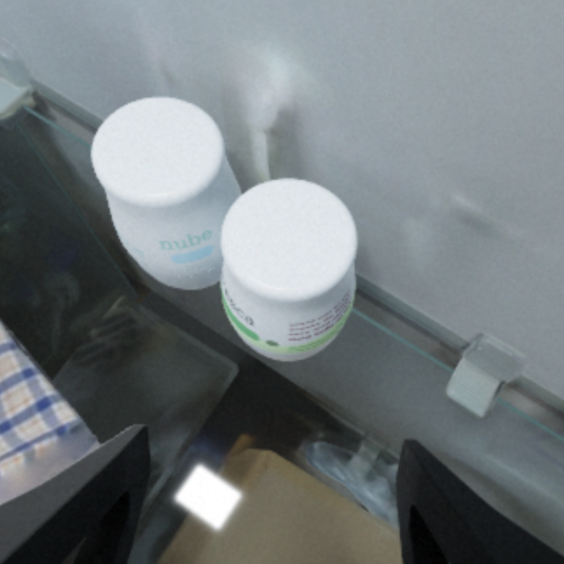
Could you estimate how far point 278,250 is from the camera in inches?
6.59

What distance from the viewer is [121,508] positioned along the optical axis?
0.345 feet

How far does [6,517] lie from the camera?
73 mm

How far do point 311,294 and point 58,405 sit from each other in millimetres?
129

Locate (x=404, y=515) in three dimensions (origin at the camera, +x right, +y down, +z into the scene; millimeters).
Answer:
(27, 52, 108)

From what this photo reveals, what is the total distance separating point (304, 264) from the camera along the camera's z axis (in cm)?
16.5

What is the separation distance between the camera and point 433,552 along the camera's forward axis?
0.326 feet

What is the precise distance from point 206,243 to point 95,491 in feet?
0.417

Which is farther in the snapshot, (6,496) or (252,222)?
(6,496)

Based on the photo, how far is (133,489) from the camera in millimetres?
108

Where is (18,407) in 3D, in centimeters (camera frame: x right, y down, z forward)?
(-11.0, 5.3, 22.1)

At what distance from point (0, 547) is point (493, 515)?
7.1 centimetres

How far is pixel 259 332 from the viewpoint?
0.191m

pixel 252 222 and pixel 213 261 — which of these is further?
pixel 213 261

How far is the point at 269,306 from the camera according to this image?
0.561 feet

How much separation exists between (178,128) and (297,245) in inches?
2.46

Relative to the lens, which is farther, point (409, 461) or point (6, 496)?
point (6, 496)

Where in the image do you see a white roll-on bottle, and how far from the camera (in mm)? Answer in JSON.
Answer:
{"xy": [264, 297], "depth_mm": 165}
